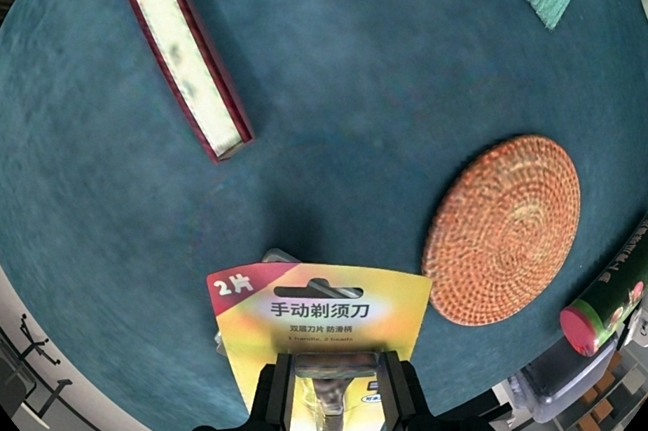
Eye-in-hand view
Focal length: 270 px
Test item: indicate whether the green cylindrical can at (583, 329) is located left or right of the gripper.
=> It's right for the green cylindrical can at (583, 329).
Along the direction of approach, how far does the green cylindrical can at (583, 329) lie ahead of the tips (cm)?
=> The green cylindrical can at (583, 329) is 3.0 centimeters ahead.
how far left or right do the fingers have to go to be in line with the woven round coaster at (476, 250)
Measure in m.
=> 0.098 meters right, approximately.
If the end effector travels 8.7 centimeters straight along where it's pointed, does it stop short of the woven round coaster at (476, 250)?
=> no
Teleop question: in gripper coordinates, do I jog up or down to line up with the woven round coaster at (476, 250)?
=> In the end effector's frame, pointing straight at the woven round coaster at (476, 250) requires the gripper to move up.
